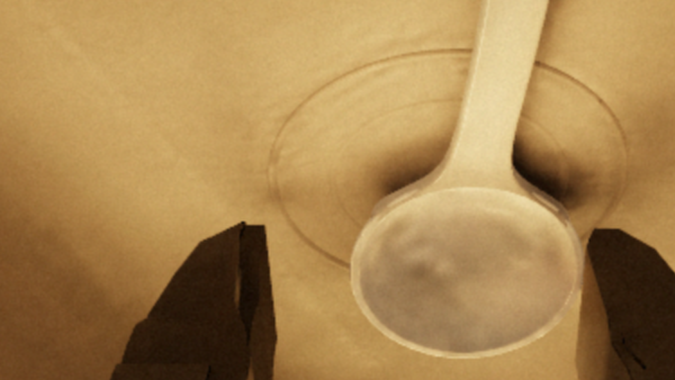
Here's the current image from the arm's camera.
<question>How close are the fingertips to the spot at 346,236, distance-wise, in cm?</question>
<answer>1.9 cm.</answer>
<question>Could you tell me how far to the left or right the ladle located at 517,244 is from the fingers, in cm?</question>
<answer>Right 1.6 cm.</answer>
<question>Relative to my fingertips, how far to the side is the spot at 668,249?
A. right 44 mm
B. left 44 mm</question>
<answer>A</answer>
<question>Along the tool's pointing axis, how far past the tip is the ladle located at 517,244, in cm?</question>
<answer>0.8 cm.</answer>
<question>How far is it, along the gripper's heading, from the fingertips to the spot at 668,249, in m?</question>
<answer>0.015 m.</answer>
